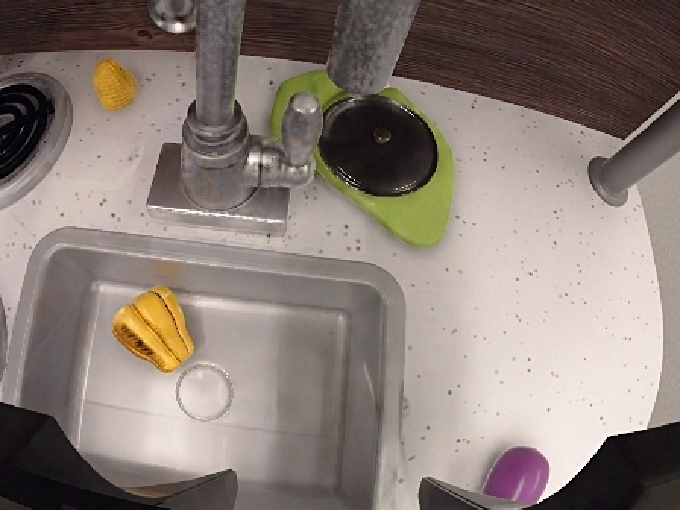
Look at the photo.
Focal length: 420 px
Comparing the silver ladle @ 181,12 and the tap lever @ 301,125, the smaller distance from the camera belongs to the tap lever.
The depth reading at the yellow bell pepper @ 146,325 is 25.5 centimetres.
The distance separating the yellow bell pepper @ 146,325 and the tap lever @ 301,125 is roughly 16.4 centimetres.
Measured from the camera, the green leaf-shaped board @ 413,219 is 28.2 centimetres away.
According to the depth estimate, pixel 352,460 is 26.5 centimetres from the camera.
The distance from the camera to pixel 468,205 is 30.5 centimetres.
